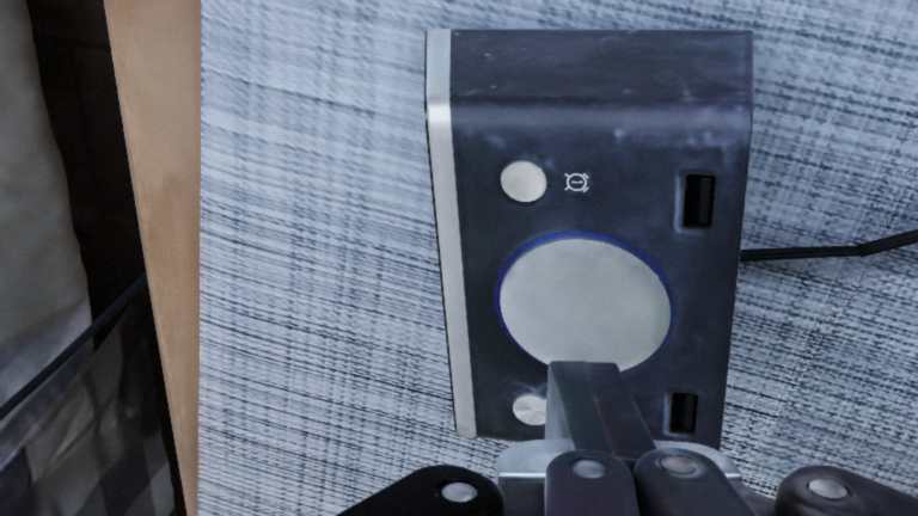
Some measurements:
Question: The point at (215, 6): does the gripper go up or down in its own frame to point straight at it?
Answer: Up.

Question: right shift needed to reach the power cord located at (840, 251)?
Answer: Yes.

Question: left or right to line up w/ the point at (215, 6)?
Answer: Left.

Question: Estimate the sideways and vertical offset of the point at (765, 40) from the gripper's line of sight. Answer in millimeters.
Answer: Right: 58 millimeters, up: 62 millimeters.

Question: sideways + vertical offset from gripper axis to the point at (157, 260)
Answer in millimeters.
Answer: Left: 127 millimeters, down: 19 millimeters.

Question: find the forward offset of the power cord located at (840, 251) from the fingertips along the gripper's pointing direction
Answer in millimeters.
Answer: 88 millimeters.

